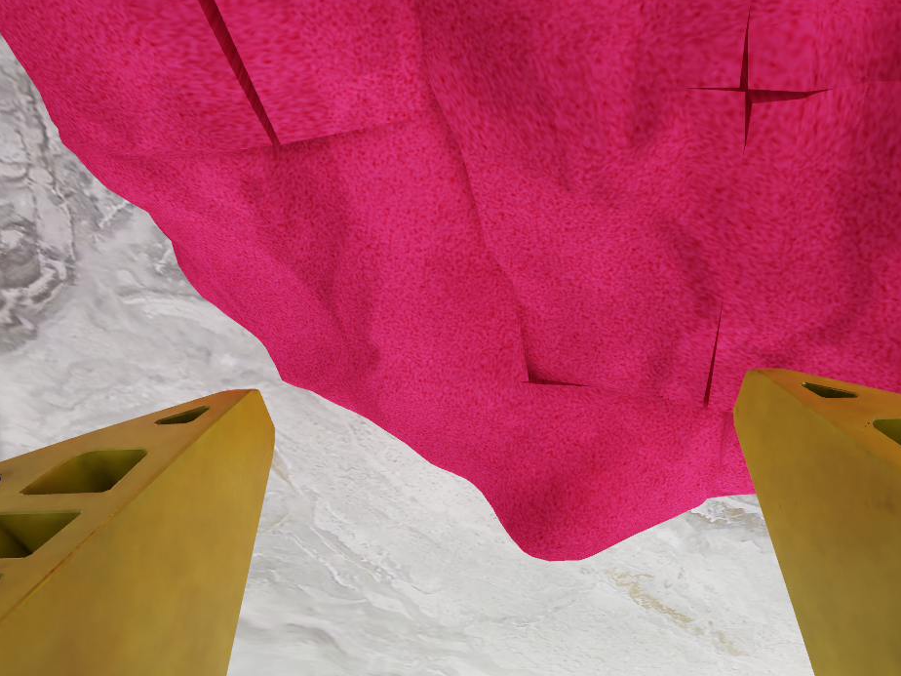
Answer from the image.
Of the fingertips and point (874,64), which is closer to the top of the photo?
Point (874,64) is nearer the top of the photo than the fingertips.
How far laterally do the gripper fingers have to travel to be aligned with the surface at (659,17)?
Estimate: 2.3 centimetres right.
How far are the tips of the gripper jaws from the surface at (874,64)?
It's 8.2 centimetres.
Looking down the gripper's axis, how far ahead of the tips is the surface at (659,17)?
Still 2.3 centimetres.
